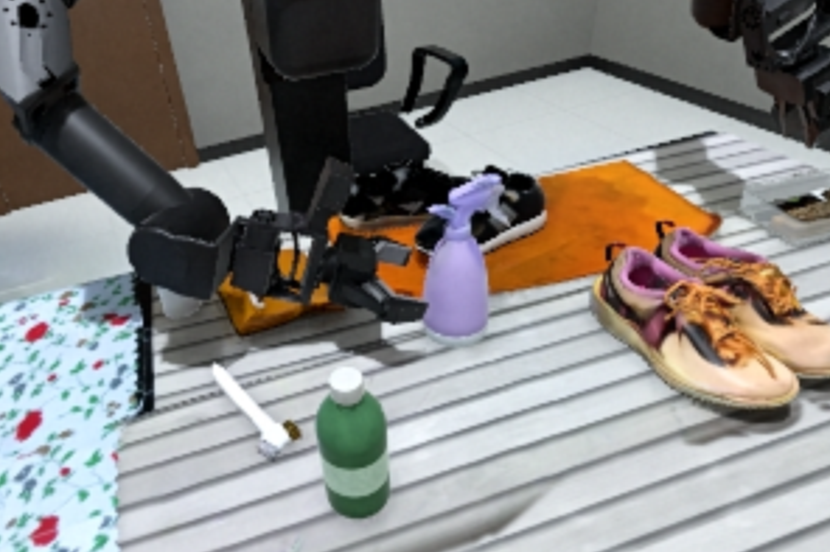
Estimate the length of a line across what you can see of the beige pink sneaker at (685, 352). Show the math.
Physical size ≈ 11.7 cm
Edge pixels: (668, 386), (718, 289)
Apparent size = √((718 − 668)² + (386 − 289)²) = 109 px
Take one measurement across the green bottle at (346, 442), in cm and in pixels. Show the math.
Physical size ≈ 6.0 cm
Edge pixels: (317, 445), (386, 440)
Apparent size = √((386 − 317)² + (445 − 440)²) = 69 px
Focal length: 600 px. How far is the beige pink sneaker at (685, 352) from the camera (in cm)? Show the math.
Depth = focal length × physical size / apparent size = 600 × 11.7 / 109 = 64.4 cm
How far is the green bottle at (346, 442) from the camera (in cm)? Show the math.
Depth = focal length × physical size / apparent size = 600 × 6.0 / 69 = 52.2 cm
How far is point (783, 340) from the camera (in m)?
0.66
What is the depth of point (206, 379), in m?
0.75
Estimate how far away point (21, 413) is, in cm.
72.8
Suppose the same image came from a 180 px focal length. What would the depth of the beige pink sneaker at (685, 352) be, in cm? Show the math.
Depth = focal length × physical size / apparent size = 180 × 11.7 / 109 = 19.3 cm
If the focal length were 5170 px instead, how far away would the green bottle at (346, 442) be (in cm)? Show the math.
Depth = focal length × physical size / apparent size = 5170 × 6.0 / 69 = 449.6 cm
